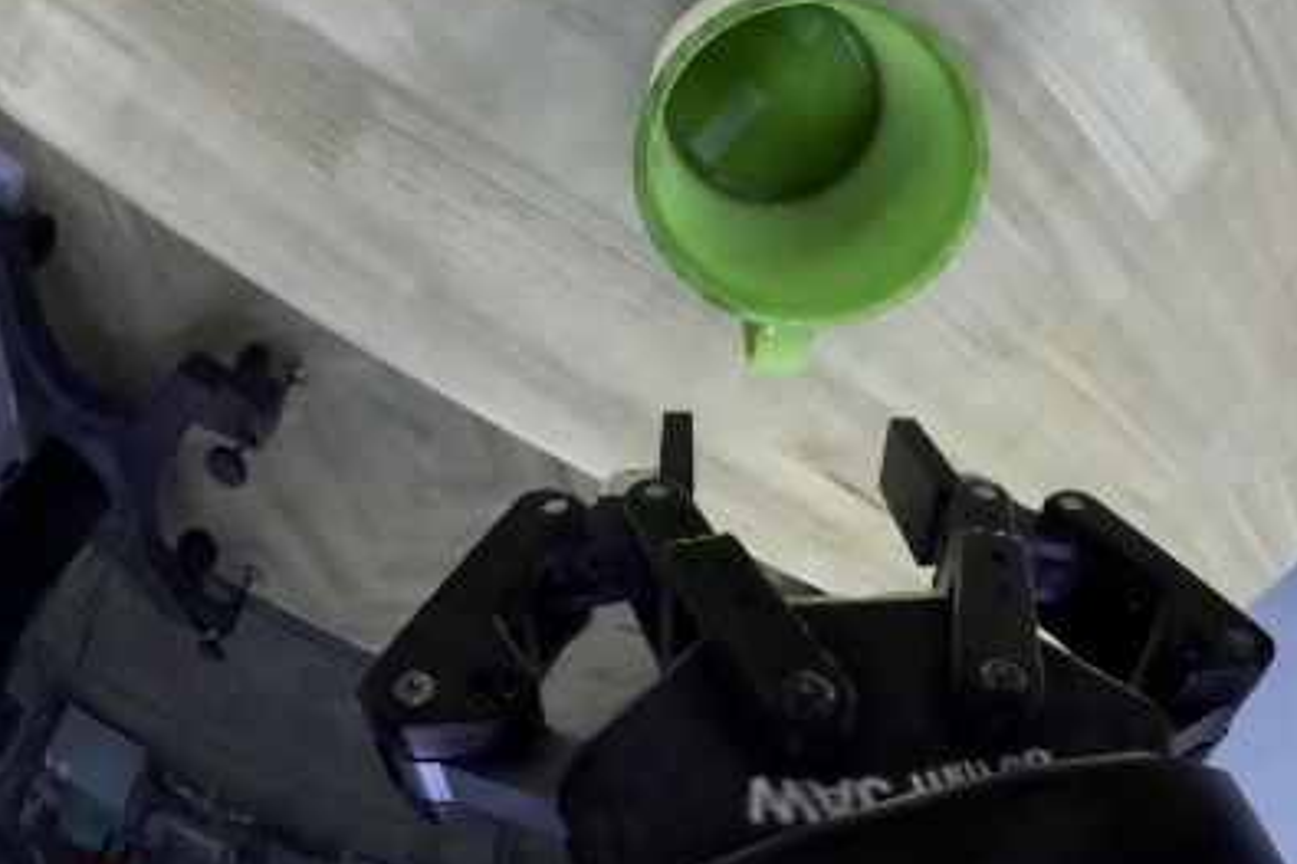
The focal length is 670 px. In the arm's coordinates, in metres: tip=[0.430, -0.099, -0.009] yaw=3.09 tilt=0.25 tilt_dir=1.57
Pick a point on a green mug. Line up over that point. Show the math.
Green mug: at (763, 205)
Where the gripper would land: (773, 371)
Error right in the image ≈ 0.002 m
Error up in the image ≈ 0.029 m
Image right, in the arm's axes = (cos(yaw), sin(yaw)) = (cos(3.09), sin(3.09)) = (-0.999, 0.052)
Image up, in the arm's axes = (-sin(yaw), cos(yaw)) = (-0.052, -0.999)
Move = error right × image right + error up × image up = 0.002 × (-0.999, 0.052) + 0.029 × (-0.052, -0.999) = (-0.004, -0.029) m
Goal = tip + move = (0.430, -0.099) + (-0.004, -0.029) = (0.426, -0.128) m
Distance to move = √((-0.004)² + (-0.029)²) = 0.029 m
Lined up to begin with (within 0.02 m)? 0.029 ≥ 0.02, so no
